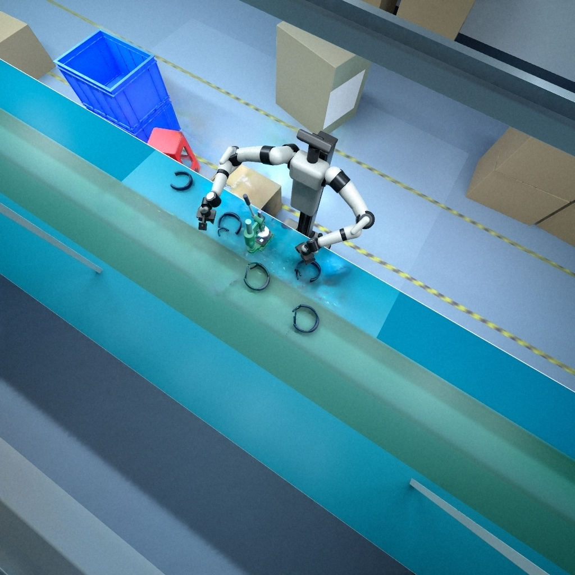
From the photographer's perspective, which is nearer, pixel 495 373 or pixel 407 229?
pixel 495 373

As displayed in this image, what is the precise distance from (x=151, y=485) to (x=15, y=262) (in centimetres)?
172.0

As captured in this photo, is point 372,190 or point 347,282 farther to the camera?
point 372,190

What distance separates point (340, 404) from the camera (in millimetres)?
1461

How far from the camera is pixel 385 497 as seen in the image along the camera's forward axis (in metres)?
1.33

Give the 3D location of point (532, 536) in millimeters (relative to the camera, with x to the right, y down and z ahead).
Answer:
(1201, 1220, 1314)

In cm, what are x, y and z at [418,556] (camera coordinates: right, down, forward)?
(61.4, 126.4, 126.1)

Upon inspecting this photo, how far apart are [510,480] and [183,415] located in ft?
6.77

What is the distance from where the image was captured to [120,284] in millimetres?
1604

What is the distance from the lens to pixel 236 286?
1.65m

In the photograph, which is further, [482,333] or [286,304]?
[482,333]

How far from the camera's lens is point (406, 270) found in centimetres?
256.3

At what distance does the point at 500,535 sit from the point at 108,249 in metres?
2.62

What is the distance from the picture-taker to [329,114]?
2.78 m

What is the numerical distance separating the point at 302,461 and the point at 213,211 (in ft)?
4.67

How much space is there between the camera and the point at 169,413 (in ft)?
6.75

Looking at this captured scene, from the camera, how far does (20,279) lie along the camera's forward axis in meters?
1.58

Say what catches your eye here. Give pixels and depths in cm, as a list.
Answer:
- green hand press (255,239): 171.0 cm
